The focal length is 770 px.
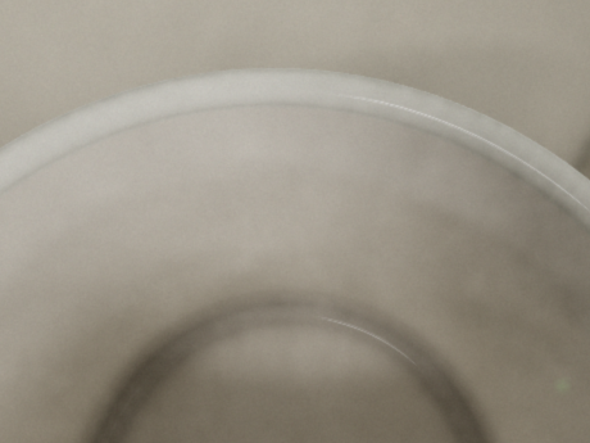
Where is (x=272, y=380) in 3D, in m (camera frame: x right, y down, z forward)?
(-0.004, 0.026, 0.126)

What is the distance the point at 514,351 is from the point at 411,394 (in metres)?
0.04

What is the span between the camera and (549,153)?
0.217 ft

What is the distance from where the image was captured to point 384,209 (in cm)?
8.2

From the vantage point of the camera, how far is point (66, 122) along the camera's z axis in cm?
6.8

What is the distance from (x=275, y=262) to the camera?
109 mm

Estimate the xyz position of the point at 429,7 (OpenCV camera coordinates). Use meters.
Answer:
(0.031, -0.049, 0.176)

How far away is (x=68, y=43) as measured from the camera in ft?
0.58

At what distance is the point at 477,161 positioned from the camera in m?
0.07

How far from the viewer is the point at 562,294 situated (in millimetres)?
72

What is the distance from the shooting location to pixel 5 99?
0.17 metres

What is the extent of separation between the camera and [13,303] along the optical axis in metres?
0.08

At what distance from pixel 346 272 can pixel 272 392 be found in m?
0.03

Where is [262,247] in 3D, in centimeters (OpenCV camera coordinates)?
(-0.4, 0.3, 10.2)
